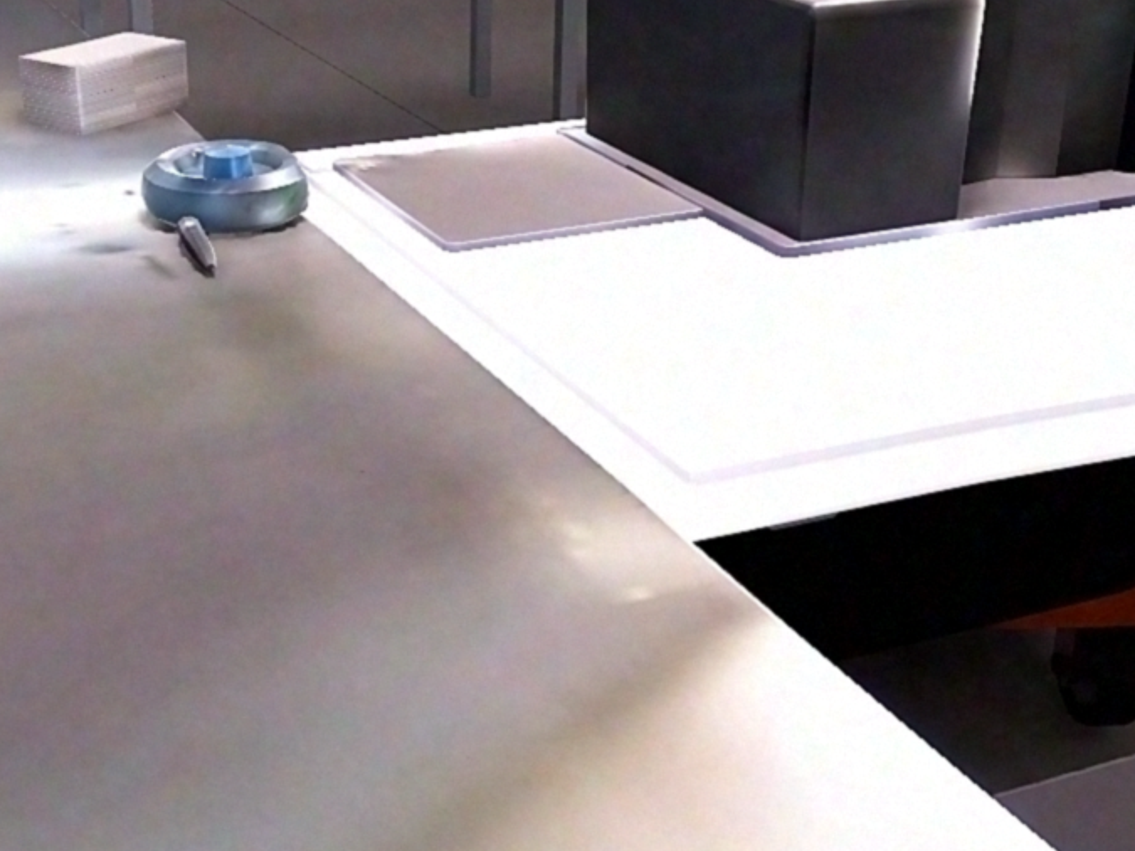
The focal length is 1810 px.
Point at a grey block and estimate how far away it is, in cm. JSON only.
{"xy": [98, 88], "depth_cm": 140.6}
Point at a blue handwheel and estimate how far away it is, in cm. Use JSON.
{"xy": [263, 182], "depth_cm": 116.7}
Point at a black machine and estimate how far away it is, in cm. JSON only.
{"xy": [1115, 88], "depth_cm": 113.3}
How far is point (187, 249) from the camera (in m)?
1.131
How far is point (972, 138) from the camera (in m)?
1.117
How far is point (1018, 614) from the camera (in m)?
1.044
